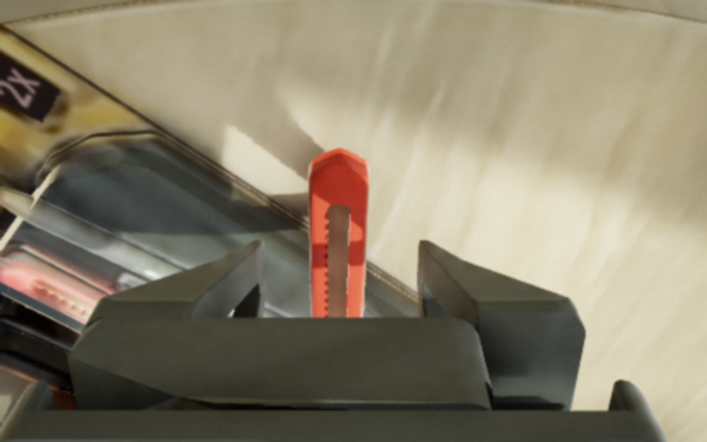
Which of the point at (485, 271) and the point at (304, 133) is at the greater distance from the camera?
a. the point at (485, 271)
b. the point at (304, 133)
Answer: b. the point at (304, 133)
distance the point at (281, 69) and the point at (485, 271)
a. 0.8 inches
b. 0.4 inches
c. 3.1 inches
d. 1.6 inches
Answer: c. 3.1 inches
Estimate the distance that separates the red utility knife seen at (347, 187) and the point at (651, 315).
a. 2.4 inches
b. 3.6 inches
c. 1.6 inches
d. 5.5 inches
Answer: d. 5.5 inches
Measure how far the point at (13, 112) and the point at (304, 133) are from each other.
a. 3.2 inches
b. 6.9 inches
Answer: a. 3.2 inches
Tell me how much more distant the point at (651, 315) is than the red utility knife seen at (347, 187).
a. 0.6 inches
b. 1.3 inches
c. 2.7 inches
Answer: c. 2.7 inches
